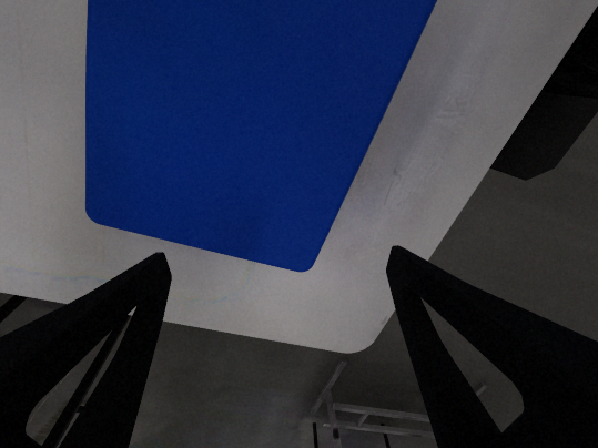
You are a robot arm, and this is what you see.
1. The spot at (50,264) is how far from the camera?
0.314 metres
2. What's the distance to the spot at (482,406) from the camera position?
0.086 metres
3. So how much further back is the spot at (596,130) than the spot at (199,130), then?
0.932 metres
4. The spot at (160,378) vs the spot at (331,103): is the first one farther from the camera? Reply YES or NO.
YES
5. Report the point-to-point distance between the spot at (331,103) and the spot at (189,324).
0.339 metres
